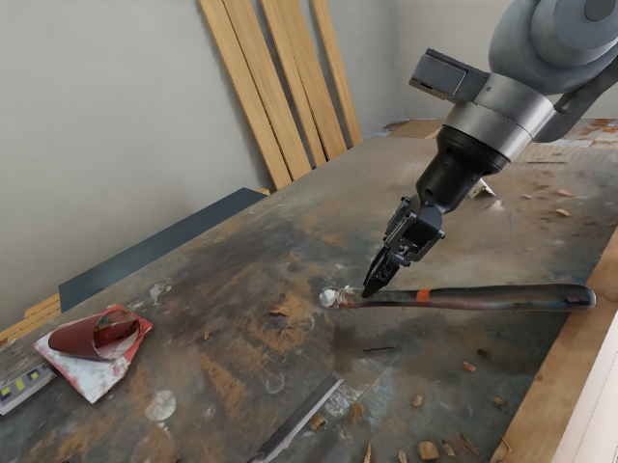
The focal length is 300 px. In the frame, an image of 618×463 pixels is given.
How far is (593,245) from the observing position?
44.5cm

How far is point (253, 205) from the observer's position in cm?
86.9

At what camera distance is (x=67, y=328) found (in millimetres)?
499

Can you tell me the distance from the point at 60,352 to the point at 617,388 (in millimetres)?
904

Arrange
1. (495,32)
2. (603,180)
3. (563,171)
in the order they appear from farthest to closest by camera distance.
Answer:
(563,171)
(603,180)
(495,32)

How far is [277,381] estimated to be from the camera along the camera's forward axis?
390mm

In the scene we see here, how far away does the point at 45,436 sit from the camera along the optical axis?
1.341ft

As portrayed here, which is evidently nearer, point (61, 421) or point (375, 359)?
point (375, 359)

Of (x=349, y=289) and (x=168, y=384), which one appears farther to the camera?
(x=168, y=384)

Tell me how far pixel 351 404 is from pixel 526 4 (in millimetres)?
411

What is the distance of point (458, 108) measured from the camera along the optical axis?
274 millimetres

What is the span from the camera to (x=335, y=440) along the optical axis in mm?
317

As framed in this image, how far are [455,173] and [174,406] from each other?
44.5 cm

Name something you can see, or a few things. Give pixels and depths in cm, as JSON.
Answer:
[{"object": "rolled red brown sandpaper", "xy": [77, 339], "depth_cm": 47.2}]

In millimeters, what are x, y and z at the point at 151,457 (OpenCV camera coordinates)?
(-186, 266, 350)

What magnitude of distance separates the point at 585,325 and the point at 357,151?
2.658 ft

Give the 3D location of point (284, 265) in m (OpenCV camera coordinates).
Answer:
(-0.049, 0.068, 0.594)

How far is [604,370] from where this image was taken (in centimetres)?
34.0
